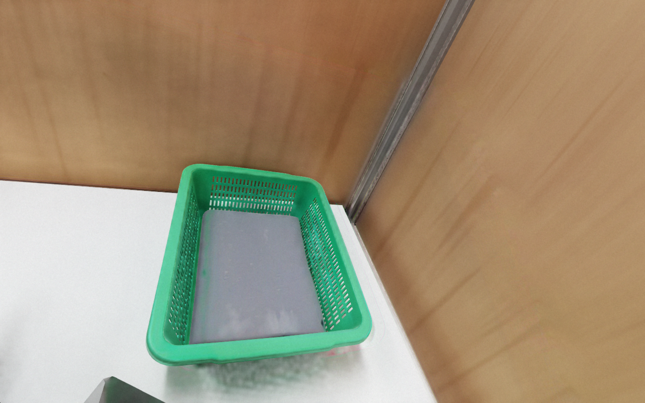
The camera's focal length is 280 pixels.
What distance is the green plastic basket at (182, 249) from the camera at? Tell me briefly.
40.4 cm or so.
how far away is point (166, 348) from the camera in this shot
Tell me briefly.
Roughly 28.6 cm.
Let me know the depth of point (589, 73). Tell me briefly.
Maybe 32.2 cm.
Using depth, how far is point (166, 348) from the green plastic basket at (182, 249)? Tell me briefly.
It comes to 14.8 cm.
